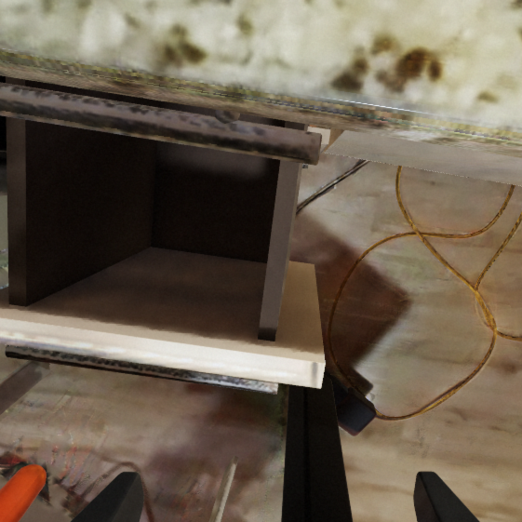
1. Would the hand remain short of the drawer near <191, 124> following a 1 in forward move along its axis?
yes
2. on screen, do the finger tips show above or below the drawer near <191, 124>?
below
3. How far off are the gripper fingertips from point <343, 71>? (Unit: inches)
3.8
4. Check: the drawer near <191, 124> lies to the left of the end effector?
yes
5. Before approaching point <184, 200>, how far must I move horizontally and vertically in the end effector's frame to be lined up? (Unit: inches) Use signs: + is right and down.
-5.1, 1.0
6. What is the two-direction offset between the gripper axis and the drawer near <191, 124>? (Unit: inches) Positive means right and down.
-1.4, -3.1
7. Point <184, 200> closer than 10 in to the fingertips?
no
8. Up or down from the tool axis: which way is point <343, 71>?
up
